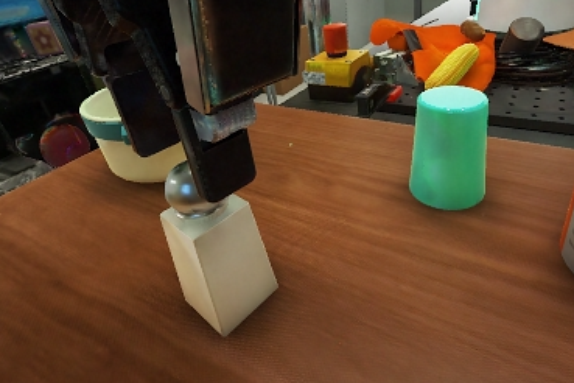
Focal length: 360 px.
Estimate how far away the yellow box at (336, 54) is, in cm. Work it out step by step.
Physical size ≈ 10.9 cm
Opposite edges: (336, 23), (336, 102)
Size in pixels = 102 − 23 = 79 px
Distance = focal length × physical size / size in pixels = 360 × 10.9 / 79 = 49.7 cm
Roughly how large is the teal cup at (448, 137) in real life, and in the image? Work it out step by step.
Physical size ≈ 7.7 cm
Opposite edges: (446, 209), (451, 85)
Size in pixels = √((451 − 446)² + (209 − 85)²) = 124 px
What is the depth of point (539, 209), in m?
0.218
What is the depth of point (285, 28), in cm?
9.3
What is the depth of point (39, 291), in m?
0.203
